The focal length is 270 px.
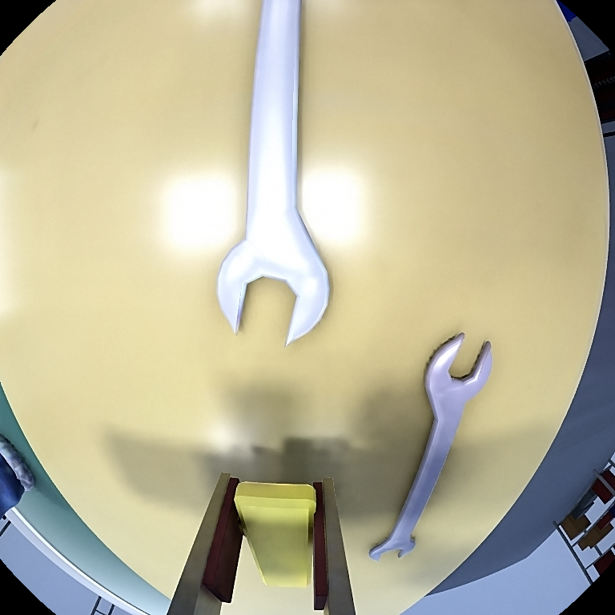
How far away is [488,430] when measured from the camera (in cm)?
9.9

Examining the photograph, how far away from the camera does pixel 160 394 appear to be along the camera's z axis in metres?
0.094

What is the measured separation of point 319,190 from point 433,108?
49 mm

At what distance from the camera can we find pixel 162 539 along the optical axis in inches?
5.24

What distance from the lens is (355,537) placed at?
12.2cm

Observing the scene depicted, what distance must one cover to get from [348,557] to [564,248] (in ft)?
0.718

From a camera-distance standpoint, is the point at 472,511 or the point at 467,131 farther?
the point at 472,511

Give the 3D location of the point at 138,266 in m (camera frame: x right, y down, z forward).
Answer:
(-0.058, -0.014, 0.080)

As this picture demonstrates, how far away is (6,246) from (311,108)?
15.9cm

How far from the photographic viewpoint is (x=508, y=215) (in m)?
0.074

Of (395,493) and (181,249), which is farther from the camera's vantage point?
(395,493)

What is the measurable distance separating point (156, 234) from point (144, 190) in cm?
1.6

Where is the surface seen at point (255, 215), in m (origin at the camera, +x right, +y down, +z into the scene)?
(-0.015, -0.026, 0.072)

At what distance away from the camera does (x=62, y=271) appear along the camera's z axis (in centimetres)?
8.0

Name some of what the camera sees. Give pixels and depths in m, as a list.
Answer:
- steel wrench [275, 251]: 0.075 m
- yellow utility knife [286, 554]: 0.073 m

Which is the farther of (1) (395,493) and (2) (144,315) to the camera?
(1) (395,493)

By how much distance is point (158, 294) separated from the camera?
8.3cm

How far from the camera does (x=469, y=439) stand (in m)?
0.100
